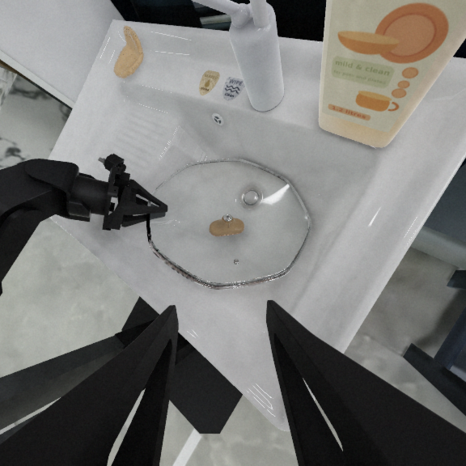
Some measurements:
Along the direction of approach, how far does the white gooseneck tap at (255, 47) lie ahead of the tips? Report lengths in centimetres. 22 centimetres
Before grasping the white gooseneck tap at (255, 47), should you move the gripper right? yes
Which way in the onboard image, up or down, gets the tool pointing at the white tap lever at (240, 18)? up
